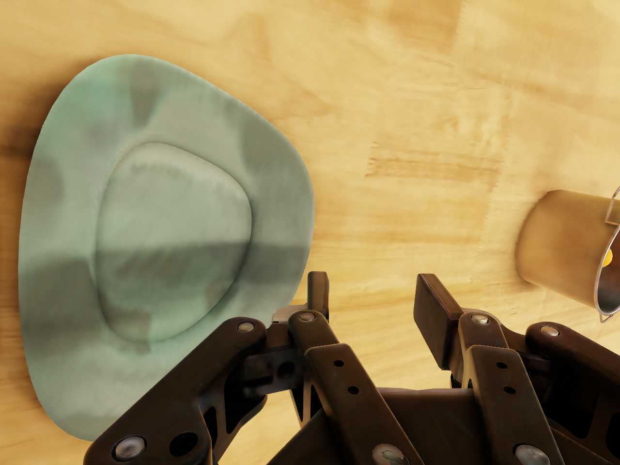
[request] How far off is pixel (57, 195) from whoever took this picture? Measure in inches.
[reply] 5.9 in.
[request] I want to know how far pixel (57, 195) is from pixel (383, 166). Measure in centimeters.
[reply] 17.5 cm.
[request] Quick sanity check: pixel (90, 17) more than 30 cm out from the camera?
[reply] No.
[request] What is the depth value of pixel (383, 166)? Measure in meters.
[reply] 0.251 m.
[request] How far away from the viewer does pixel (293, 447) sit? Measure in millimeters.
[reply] 80 mm.
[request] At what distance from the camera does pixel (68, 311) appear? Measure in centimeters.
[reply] 16.5 cm.
